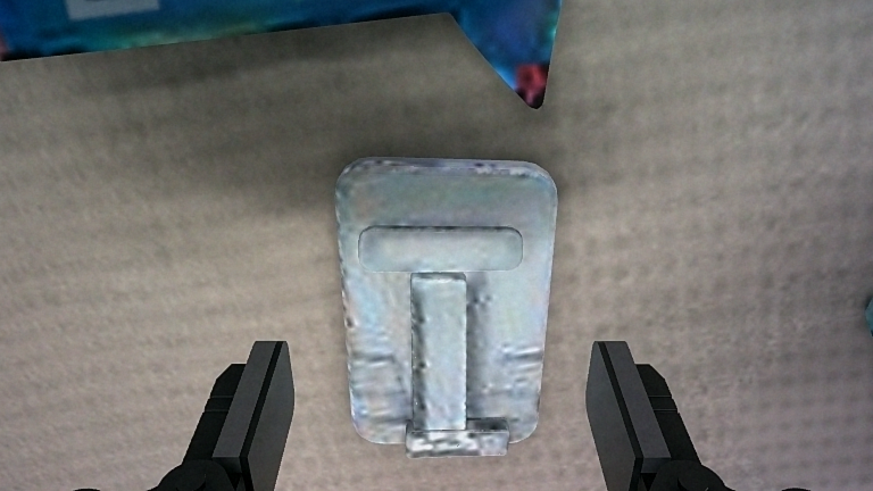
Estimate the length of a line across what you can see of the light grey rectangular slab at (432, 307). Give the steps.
Physical size ≈ 6.6 cm
Endpoints: (343, 305), (547, 311)
Size in pixels = sqrt((547 - 343)^2 + (311 - 305)^2) = 204 px
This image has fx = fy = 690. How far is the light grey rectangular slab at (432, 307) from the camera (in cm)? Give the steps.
Distance = focal length * physical size / size in pixels = 690 * 6.6 / 204 = 22.3 cm
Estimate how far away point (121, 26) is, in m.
0.159
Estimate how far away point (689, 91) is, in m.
0.198
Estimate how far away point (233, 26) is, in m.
0.166
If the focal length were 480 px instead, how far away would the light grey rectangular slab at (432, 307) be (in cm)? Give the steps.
Distance = focal length * physical size / size in pixels = 480 * 6.6 / 204 = 15.5 cm
